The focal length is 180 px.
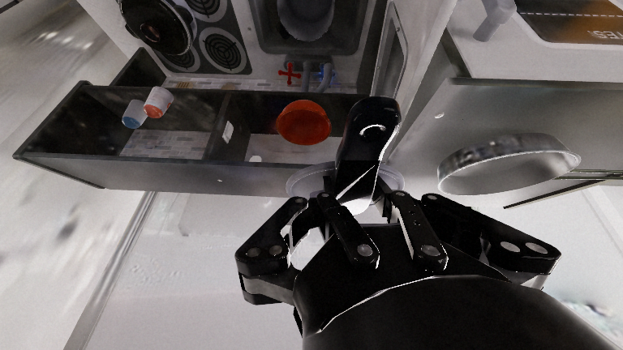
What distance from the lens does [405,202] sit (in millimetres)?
114

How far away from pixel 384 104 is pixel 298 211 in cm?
7.5

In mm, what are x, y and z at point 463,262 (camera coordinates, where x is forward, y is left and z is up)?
(73, -61, -36)

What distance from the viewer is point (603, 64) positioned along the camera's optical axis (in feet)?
0.505

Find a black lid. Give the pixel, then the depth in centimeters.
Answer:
(171, 29), 37.7 centimeters

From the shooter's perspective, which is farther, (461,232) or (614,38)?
(614,38)

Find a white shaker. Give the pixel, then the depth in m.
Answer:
[133,114], 0.366 m

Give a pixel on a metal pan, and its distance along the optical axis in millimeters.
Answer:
[544,162], 211 millimeters

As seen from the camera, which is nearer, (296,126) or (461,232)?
(461,232)

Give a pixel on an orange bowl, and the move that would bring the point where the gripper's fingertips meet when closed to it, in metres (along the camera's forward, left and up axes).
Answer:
(315,125), offset (0.227, 0.026, 0.118)

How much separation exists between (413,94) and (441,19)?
0.057 m

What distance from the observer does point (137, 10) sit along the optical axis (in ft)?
1.147

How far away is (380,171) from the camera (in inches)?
6.24

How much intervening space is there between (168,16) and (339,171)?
48.9 cm

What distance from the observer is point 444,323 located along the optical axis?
0.032 m

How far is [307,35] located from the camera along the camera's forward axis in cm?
44.8

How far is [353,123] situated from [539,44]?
21.9cm

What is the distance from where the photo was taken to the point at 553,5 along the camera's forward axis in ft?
0.655

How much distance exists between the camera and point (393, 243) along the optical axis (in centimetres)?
8.4

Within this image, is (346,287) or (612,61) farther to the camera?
(612,61)

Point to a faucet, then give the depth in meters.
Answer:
(328, 66), 0.397 meters

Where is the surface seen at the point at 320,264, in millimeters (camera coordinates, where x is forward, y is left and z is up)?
(74, -4, -37)
